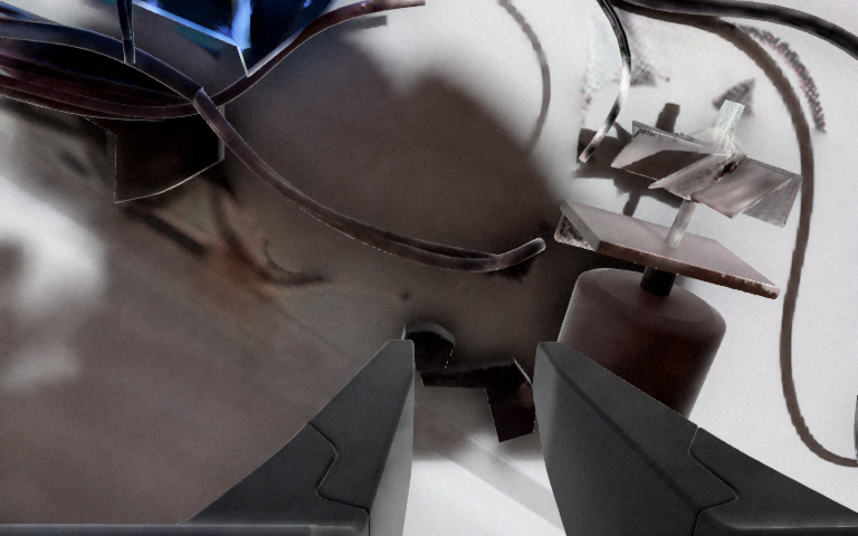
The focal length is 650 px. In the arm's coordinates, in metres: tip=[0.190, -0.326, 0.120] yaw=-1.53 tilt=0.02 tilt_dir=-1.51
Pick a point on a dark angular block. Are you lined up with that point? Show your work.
Dark angular block: pixel (520, 409)
Where the gripper would land: (447, 252)
Offset right in the image ≈ 0.022 m
Offset up in the image ≈ -0.044 m
Image right, in the arm's axes = (cos(yaw), sin(yaw)) = (cos(-1.53), sin(-1.53)) = (0.041, -0.999)
Image up, in the arm's axes = (-sin(yaw), cos(yaw)) = (0.999, 0.041)
Move = offset right × image right + offset up × image up = 0.022 × (0.041, -0.999) + (-0.044) × (0.999, 0.041) = (-0.043, -0.024) m
Goal = tip + move = (0.190, -0.326) + (-0.043, -0.024) = (0.147, -0.350) m
Length of the move = √((-0.043)² + (-0.024)²) = 0.049 m
Lined up (within 0.02 m)? 0.049 ≥ 0.02, so no
